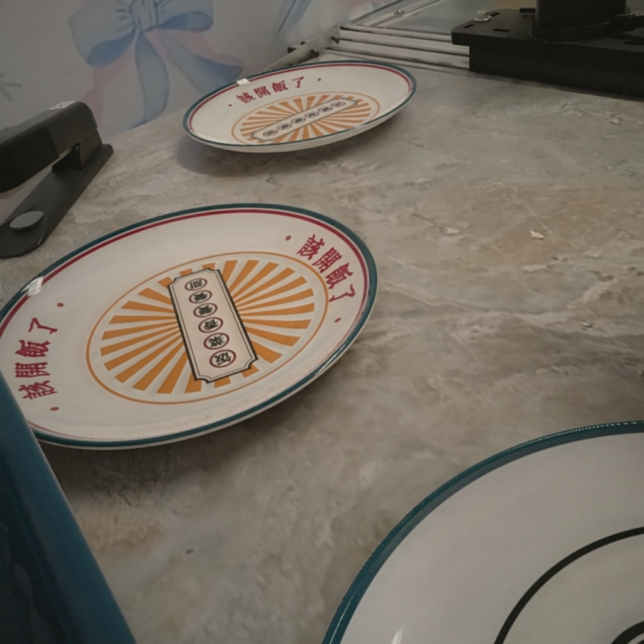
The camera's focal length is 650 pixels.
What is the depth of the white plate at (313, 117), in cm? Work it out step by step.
True span ≈ 17.6 cm
Opposite edges: (183, 127), (416, 85)
Span in the image = √((416 − 183)² + (127 − 85)²) = 237 px
Depth = focal length × true span ÷ span in the image = 650 × 17.6 ÷ 237 = 48.3 cm
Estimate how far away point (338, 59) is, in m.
0.635
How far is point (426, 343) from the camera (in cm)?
27.3
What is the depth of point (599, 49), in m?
0.454
